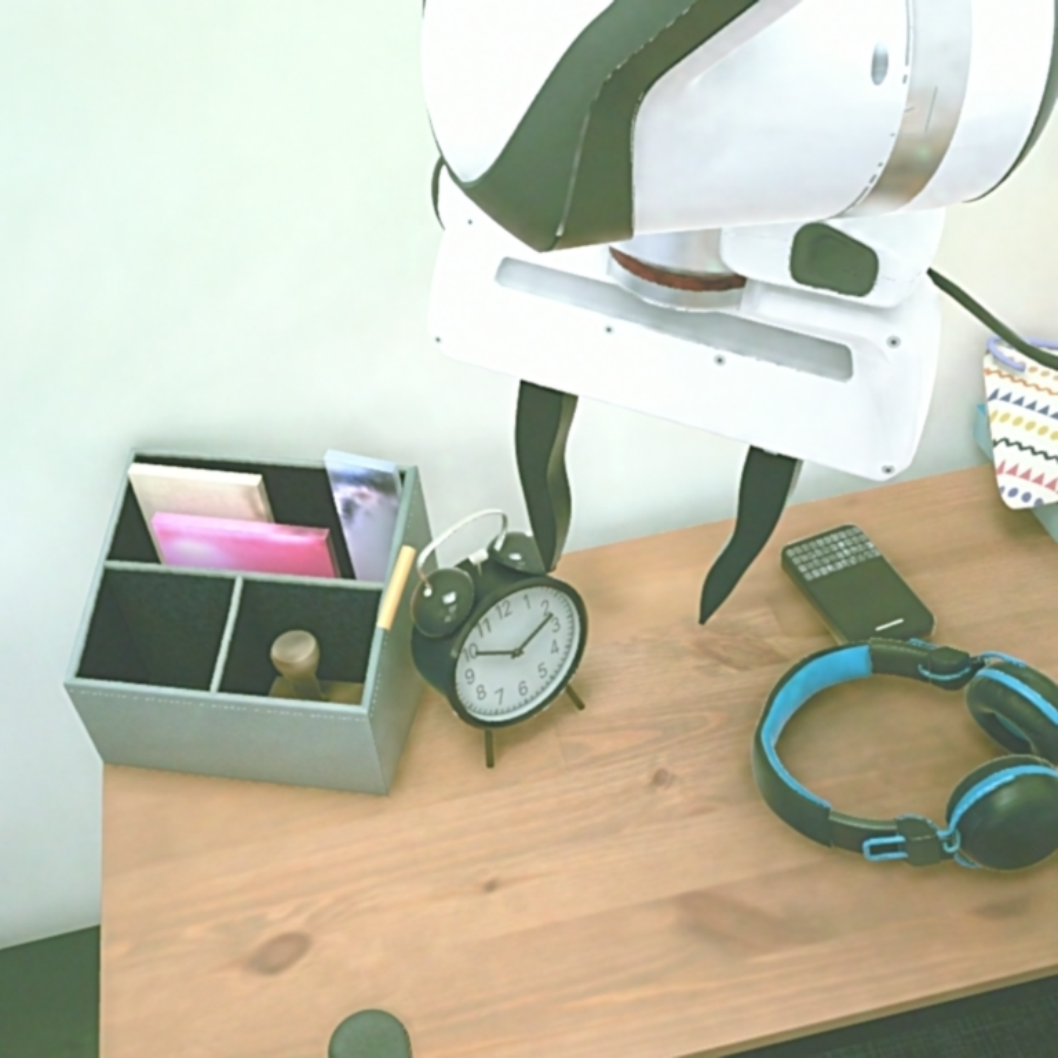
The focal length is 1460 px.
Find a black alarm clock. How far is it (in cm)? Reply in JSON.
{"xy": [485, 641], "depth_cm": 78.4}
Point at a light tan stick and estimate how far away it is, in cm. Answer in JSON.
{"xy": [387, 620], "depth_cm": 79.1}
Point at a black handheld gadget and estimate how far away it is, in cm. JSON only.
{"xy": [874, 602], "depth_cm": 87.9}
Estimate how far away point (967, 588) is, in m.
0.900
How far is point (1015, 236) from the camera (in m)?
0.901
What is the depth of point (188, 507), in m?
0.860
